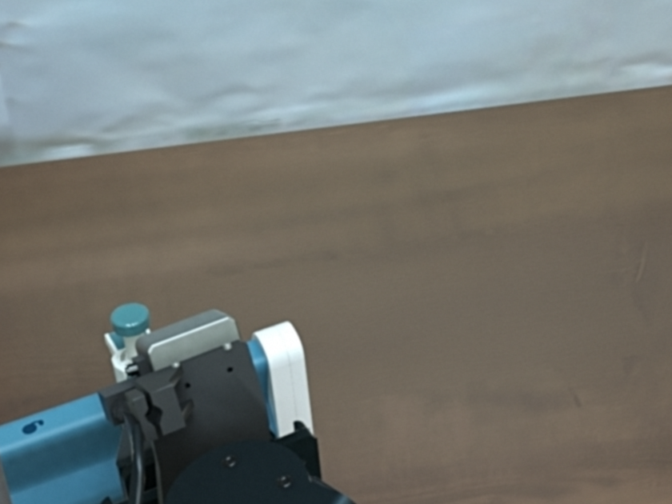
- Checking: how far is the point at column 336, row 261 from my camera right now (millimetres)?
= 1155
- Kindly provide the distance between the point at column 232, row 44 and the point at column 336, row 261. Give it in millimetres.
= 213
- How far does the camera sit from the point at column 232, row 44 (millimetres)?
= 1190
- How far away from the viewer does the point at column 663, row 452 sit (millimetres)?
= 1045
